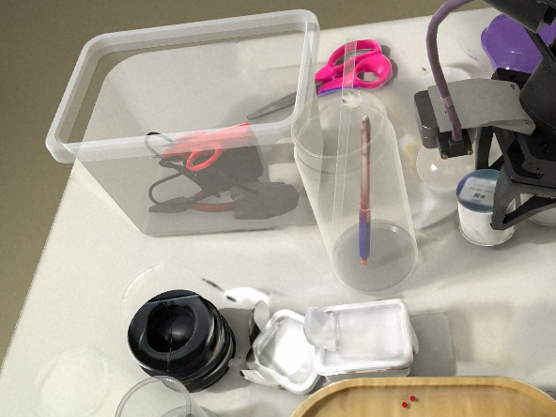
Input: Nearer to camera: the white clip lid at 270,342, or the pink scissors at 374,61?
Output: white clip lid
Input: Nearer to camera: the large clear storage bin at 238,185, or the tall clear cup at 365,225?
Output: tall clear cup
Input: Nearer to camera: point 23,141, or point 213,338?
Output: point 213,338
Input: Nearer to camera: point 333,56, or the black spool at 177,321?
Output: black spool at 177,321
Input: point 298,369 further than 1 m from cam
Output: No
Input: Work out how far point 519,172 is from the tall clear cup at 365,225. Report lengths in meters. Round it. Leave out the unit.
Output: 0.12
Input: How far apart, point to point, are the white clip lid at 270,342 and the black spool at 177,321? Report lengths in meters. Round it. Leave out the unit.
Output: 0.08
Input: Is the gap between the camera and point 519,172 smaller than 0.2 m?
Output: No
